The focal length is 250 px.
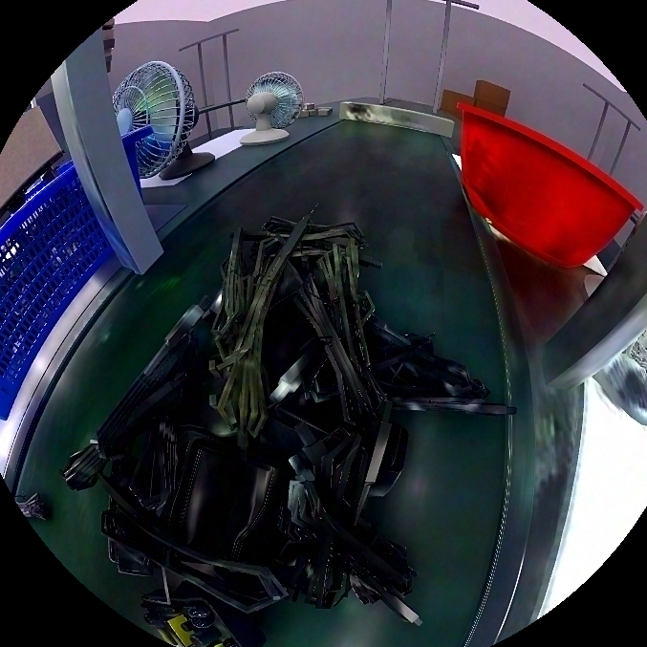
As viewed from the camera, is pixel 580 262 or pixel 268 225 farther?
pixel 580 262

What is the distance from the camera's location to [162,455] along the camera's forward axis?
85 mm

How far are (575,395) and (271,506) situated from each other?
0.883 feet

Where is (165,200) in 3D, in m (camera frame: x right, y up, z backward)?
(-0.284, 0.215, -0.355)

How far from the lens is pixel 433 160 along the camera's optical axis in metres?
0.503

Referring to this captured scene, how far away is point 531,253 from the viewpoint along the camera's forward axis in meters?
0.275

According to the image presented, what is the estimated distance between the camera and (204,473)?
97mm

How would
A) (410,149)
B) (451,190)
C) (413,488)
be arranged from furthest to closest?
(410,149)
(451,190)
(413,488)

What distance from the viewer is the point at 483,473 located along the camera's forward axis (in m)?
0.129

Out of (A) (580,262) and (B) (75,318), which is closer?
(B) (75,318)

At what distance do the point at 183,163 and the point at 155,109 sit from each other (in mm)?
152

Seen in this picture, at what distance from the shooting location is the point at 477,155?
0.252m

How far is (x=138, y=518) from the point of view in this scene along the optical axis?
71 millimetres

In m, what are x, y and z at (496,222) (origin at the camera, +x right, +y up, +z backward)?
(0.250, 0.145, -0.288)

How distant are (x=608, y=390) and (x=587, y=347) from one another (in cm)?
13.3

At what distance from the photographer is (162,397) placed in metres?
0.102

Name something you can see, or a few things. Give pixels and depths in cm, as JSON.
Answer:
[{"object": "red tub", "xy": [534, 197], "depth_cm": 20.5}, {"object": "desk fan", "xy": [159, 100], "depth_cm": 25.9}, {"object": "blue plastic basket", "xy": [72, 291], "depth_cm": 20.9}, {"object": "tangled cable", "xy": [127, 508], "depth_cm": 7.1}]

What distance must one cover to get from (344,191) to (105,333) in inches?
14.60
